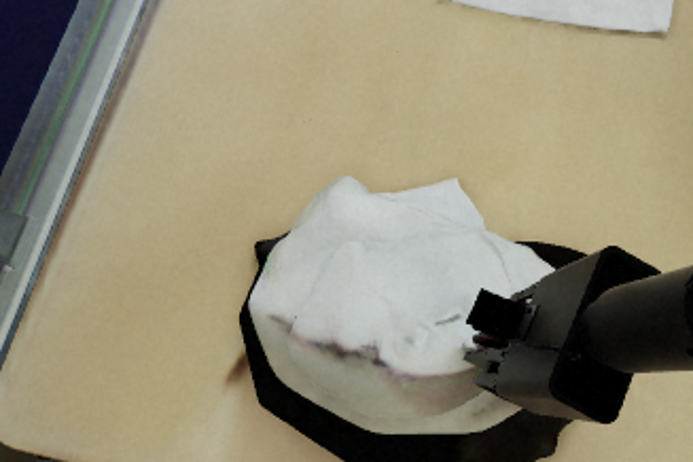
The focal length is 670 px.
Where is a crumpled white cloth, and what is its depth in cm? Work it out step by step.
Location: (397, 367)
Edges: (371, 417), (422, 235)
Size in the image = √((422 - 371)² + (417 - 235)²) = 189 px
Physical size ≈ 18.1 cm
Depth = focal length × physical size / size in the image = 670 × 18.1 / 189 = 64.2 cm
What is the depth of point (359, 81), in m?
0.846
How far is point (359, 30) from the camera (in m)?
0.871
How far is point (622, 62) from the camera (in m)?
0.851
